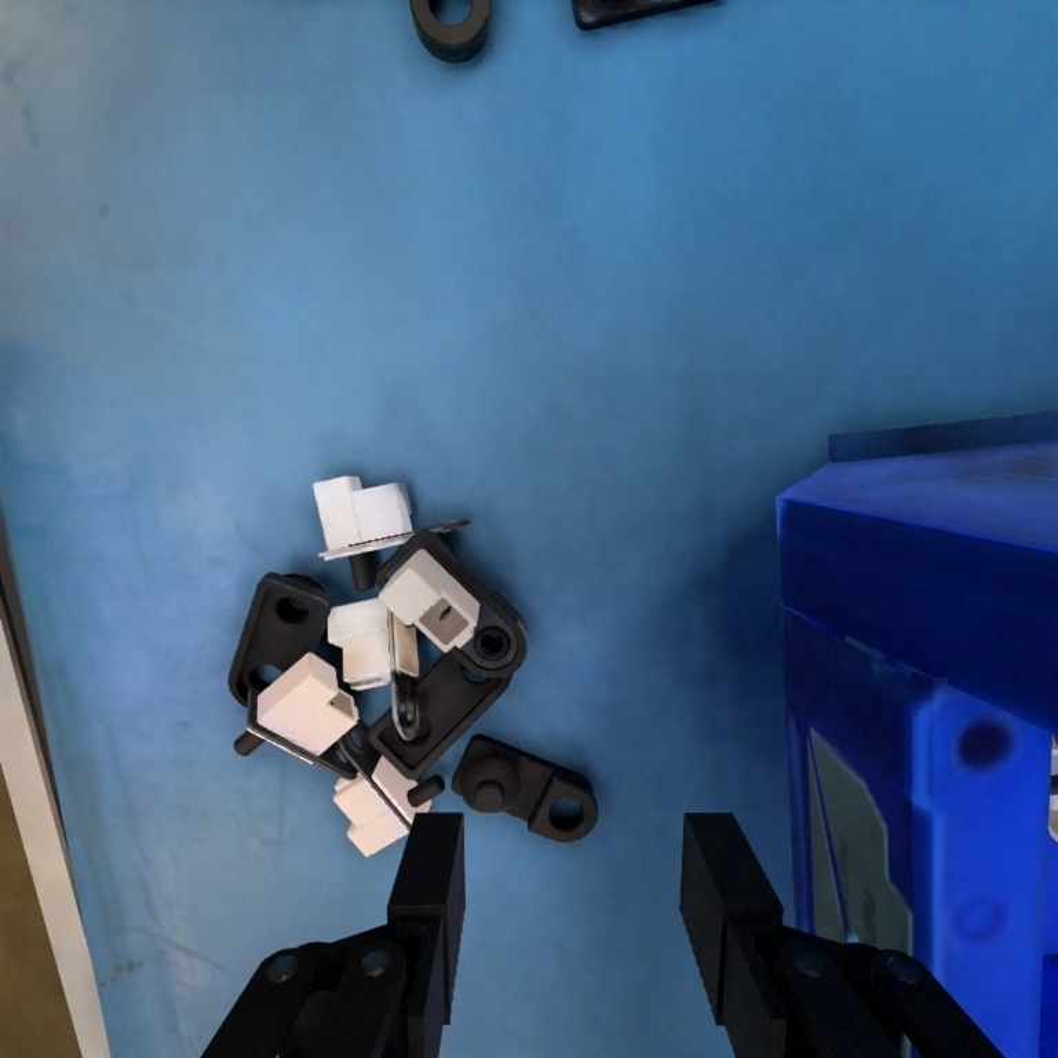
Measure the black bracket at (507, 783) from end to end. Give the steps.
Actual size ≈ 4.7 cm
Endpoints: (458, 764), (597, 820)
Apparent size = √((597 - 458)² + (820 - 764)²) = 150 px
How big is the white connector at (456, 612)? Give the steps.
Actual size ≈ 4.6 cm
Endpoints: (394, 553), (516, 669)
Apparent size = √((516 - 394)² + (669 - 553)²) = 168 px
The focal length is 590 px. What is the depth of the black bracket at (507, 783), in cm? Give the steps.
Depth = focal length · actual size / apparent size = 590 · 4.7 / 150 = 18.5 cm
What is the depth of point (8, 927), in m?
1.13
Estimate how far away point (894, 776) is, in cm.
9.2
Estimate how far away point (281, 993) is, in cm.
6.5
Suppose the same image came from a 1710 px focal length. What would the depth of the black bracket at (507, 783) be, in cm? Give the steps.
Depth = focal length · actual size / apparent size = 1710 · 4.7 / 150 = 53.6 cm
